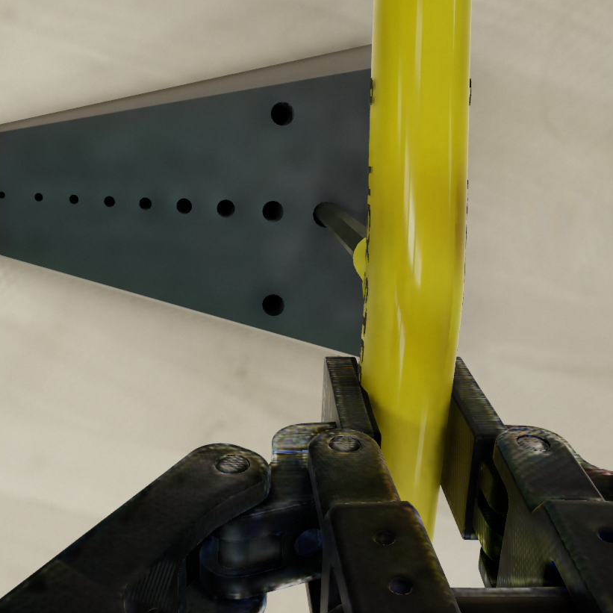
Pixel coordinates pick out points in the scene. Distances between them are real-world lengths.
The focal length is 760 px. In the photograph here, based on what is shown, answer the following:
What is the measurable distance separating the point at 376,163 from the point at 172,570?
0.08 metres

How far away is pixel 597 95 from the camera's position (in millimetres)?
342

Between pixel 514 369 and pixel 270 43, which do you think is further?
pixel 514 369

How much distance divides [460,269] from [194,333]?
22.4cm

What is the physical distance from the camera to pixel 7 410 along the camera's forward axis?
0.35 m

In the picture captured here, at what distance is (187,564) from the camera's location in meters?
0.12

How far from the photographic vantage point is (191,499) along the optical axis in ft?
0.36

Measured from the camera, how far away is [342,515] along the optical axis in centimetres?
10.0

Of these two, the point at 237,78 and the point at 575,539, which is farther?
the point at 237,78

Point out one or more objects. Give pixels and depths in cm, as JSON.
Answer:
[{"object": "yellow wrench", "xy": [404, 392], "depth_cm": 14.3}]

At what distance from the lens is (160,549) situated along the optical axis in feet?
0.32

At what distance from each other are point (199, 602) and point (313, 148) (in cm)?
20.9

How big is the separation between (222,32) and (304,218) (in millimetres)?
90

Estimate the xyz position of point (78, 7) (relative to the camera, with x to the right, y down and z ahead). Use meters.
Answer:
(-0.096, -0.126, 0.313)

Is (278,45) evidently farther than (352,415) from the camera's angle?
Yes

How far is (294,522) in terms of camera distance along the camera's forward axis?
0.12m

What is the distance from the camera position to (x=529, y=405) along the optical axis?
373 millimetres

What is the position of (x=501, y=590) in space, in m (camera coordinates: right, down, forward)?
(0.025, 0.036, 0.098)
